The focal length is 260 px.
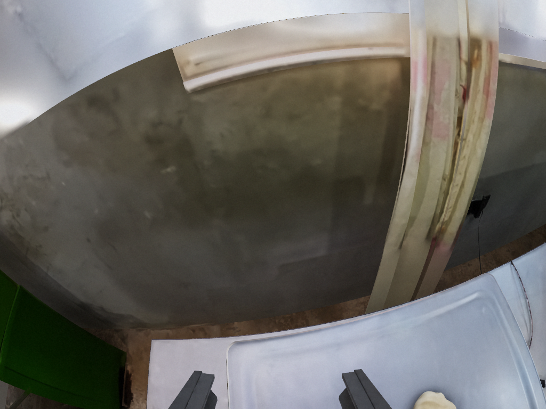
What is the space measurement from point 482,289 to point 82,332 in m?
1.349

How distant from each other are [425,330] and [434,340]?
16 millimetres

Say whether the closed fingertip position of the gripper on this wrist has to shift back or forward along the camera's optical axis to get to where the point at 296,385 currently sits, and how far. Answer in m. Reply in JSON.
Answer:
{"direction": "forward", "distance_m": 0.072}

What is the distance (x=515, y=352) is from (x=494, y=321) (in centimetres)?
4.9

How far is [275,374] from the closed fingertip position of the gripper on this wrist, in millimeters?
103

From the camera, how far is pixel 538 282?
276 mm

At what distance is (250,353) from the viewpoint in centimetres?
23.6

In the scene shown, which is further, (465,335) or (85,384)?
(85,384)

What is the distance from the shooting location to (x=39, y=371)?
20.39 inches

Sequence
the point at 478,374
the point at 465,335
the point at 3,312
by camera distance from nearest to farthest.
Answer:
the point at 478,374 < the point at 465,335 < the point at 3,312

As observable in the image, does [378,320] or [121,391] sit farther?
[121,391]

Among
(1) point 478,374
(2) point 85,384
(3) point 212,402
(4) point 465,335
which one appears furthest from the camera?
(2) point 85,384

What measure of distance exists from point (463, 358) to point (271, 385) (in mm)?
199

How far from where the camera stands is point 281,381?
21.2 centimetres

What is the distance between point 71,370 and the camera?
675 mm

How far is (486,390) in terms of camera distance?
0.144 meters

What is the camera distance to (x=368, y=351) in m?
0.216

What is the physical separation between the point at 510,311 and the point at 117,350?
1.508 m

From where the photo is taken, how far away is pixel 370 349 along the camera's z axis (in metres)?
0.217

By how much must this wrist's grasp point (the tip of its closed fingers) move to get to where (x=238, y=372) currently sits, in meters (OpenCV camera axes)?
(-0.039, 0.063, 0.089)

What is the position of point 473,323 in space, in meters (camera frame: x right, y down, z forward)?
(0.219, 0.130, 0.200)

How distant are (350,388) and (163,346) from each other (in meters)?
0.363

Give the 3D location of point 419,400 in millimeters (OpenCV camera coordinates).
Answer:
(133, 177, 157)

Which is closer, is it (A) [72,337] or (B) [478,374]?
(B) [478,374]

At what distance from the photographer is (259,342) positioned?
24.4cm

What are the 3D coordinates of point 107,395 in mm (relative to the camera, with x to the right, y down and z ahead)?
(-791, 918, 808)

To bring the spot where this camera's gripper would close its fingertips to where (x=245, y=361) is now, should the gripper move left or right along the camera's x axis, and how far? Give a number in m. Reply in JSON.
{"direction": "left", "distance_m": 0.032}
